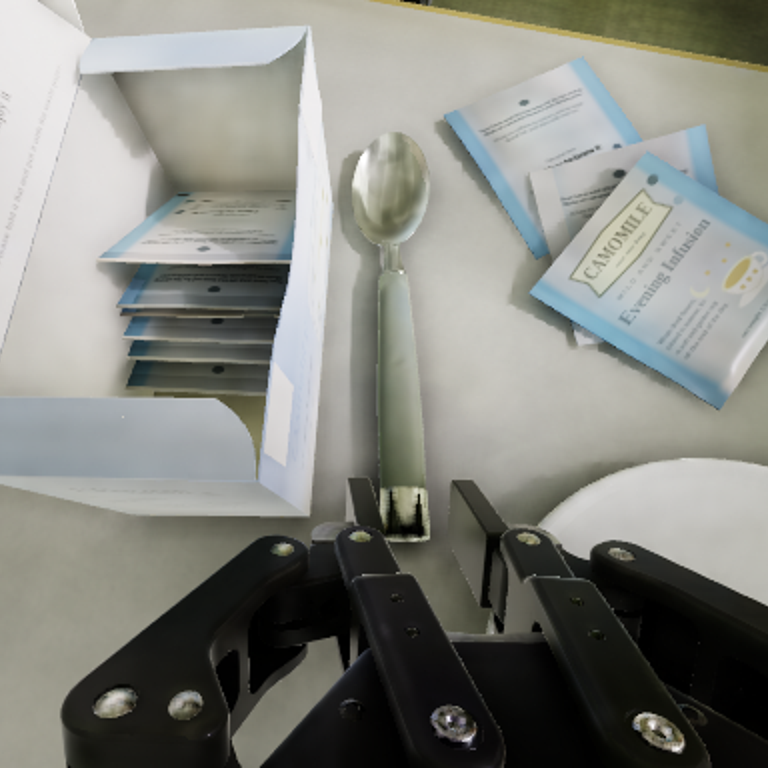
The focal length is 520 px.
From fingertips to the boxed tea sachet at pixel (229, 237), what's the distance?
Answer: 10.4 cm
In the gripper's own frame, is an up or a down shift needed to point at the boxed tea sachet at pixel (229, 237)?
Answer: up
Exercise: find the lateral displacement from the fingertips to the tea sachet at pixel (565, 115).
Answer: right 7.5 cm
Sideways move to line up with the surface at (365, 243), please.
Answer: left 0.9 cm
